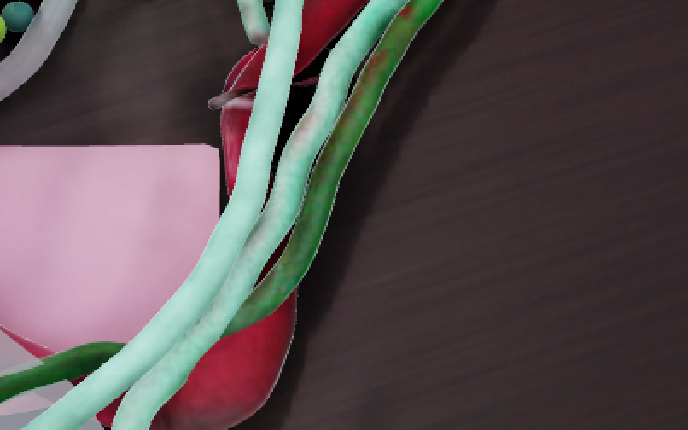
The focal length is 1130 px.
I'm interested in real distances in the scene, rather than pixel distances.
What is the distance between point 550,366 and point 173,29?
118mm

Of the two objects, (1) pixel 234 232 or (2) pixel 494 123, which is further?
(2) pixel 494 123

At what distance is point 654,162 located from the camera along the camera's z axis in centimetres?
25.9

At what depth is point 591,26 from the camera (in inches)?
10.71

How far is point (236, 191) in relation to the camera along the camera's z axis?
0.759 ft

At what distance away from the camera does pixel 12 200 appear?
0.250 metres

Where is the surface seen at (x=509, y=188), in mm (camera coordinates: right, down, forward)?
(37, -6, 256)

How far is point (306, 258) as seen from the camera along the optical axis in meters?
0.231

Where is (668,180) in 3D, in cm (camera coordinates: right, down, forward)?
(7.2, -0.8, 25.7)

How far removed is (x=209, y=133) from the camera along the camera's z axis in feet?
0.851

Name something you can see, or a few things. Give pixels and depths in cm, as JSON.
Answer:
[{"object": "long dark green strand", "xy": [364, 103], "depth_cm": 24.0}]

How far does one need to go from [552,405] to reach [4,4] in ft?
0.524

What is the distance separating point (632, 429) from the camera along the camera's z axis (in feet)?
0.774

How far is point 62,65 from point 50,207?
0.038 metres

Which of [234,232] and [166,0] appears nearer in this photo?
[234,232]

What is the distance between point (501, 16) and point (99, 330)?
120mm

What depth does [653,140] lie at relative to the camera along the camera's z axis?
0.855 ft
